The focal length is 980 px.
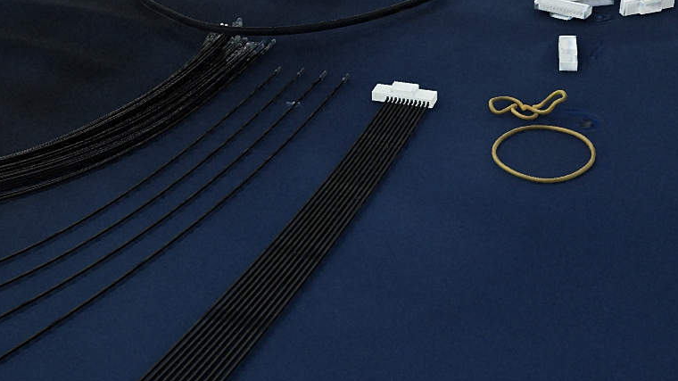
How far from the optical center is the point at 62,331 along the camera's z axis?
1.115 feet

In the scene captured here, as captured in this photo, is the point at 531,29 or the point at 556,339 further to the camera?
the point at 531,29

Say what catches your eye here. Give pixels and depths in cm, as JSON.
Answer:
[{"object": "white connector housing", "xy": [544, 4], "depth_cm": 51.7}]

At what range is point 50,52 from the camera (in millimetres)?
522

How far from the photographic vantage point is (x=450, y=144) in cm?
42.2

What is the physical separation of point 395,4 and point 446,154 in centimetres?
15.9

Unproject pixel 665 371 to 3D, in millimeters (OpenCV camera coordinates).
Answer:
(102, 57, 305)

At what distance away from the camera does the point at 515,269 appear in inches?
13.82

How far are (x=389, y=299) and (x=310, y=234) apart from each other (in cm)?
4.6

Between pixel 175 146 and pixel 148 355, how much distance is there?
133 mm

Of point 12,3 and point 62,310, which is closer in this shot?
point 62,310

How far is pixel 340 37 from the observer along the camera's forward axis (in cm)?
51.6

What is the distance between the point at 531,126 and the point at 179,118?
0.161m

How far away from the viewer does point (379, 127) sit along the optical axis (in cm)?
43.3

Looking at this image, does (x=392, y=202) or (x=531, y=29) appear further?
(x=531, y=29)

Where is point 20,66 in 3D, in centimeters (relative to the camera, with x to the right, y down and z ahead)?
(-16.7, -6.5, 51.4)

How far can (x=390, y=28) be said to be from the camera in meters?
0.522

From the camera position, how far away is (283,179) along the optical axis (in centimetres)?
40.9
